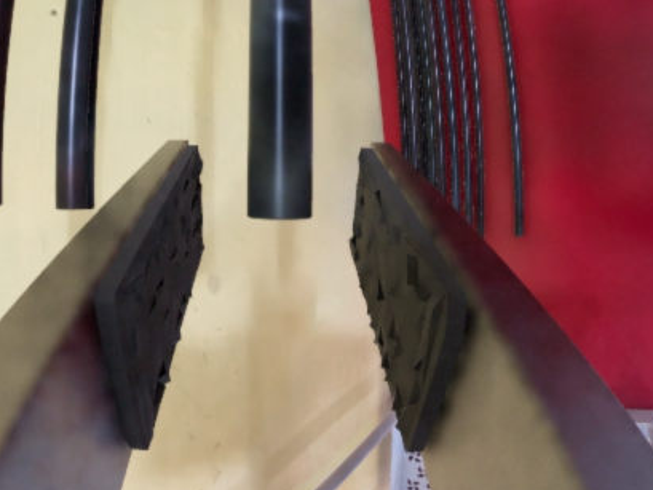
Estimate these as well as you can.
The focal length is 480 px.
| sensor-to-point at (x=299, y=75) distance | 7.5 centimetres. |
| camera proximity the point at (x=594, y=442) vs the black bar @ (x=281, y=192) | The point at (x=594, y=442). |
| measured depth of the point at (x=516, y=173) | 52.2 centimetres. |
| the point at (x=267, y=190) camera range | 7.6 centimetres. |
